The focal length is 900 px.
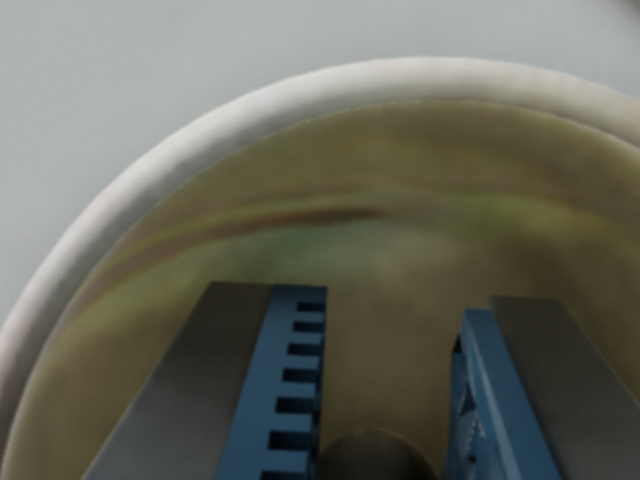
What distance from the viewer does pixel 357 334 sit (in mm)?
114

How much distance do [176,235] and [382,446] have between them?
0.134ft

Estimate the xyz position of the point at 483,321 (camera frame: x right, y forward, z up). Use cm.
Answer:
(1.2, 6.5, -0.6)

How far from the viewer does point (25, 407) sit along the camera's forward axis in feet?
0.255

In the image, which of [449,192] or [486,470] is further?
[449,192]

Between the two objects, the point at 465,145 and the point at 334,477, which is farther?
the point at 465,145

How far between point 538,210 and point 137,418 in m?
0.072

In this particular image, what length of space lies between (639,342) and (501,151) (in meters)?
0.030

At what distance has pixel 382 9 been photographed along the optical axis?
0.408ft

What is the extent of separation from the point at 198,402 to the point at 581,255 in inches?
2.84

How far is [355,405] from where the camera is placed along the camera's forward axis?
0.113m

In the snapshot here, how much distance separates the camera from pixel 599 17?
12.4 cm

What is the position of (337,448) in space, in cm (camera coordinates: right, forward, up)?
(0.1, 7.2, -1.7)

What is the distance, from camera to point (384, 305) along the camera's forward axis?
0.374 ft

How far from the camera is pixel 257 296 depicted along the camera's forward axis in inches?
2.60

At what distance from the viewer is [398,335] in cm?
11.3

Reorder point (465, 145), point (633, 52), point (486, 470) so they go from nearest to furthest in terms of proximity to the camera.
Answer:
point (486, 470)
point (465, 145)
point (633, 52)

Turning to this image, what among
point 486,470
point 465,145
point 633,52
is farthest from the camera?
point 633,52

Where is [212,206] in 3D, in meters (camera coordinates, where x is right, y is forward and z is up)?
(-0.012, 0.103, 0.004)

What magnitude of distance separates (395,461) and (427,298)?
0.148 feet

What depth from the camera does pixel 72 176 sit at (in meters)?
0.123

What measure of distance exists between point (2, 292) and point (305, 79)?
76mm
